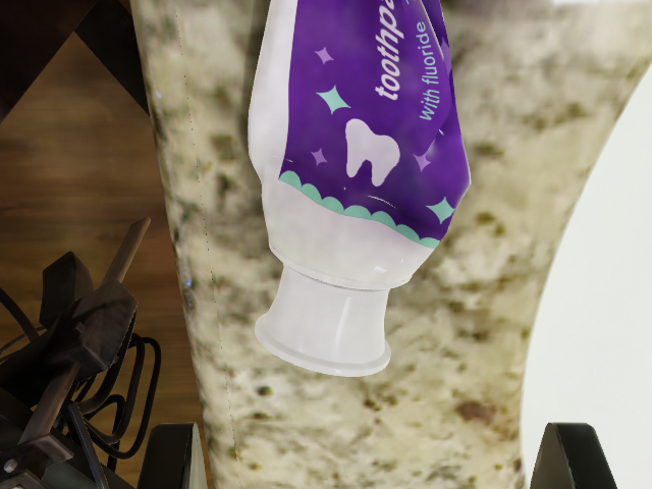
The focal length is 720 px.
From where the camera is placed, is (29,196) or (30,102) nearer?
(30,102)

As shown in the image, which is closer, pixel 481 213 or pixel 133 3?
pixel 133 3

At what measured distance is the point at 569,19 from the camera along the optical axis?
0.145 meters

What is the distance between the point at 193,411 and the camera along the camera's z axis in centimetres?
144.4

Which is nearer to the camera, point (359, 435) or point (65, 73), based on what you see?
point (359, 435)

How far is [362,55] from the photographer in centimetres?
12.5

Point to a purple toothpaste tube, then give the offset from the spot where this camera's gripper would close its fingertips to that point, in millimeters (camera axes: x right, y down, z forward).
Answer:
[392, 153], offset (5, -50, 14)

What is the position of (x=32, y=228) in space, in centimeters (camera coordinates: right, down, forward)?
(-48.1, -2.6, 118.0)

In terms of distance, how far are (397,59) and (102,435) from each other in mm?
414

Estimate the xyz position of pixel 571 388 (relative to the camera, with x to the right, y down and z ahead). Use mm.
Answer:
(114, 67, 335)

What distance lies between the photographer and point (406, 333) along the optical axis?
0.642ft

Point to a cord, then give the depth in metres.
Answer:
(99, 481), 0.416 metres

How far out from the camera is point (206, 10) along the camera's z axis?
0.471ft

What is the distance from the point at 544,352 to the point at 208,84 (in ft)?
0.710

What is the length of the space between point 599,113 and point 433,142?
50 mm

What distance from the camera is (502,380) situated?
20.7 centimetres

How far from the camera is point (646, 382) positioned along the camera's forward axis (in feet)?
1.184

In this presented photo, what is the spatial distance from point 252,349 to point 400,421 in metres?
0.052

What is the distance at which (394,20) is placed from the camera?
0.370 feet
